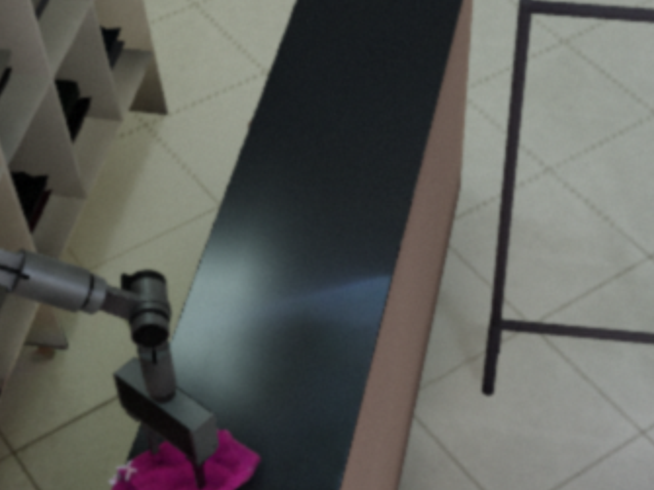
How far from the camera would you say the spot at pixel column 348, row 367 is? No need to be exact. -> about 2.3 m
The spot at pixel column 30, row 92 is how far from the camera? No need to be exact. -> about 3.3 m
Report the point-to-point distance between the spot at pixel column 135, row 446 and the spot at pixel column 73, row 188. No need to be exact. -> about 1.6 m
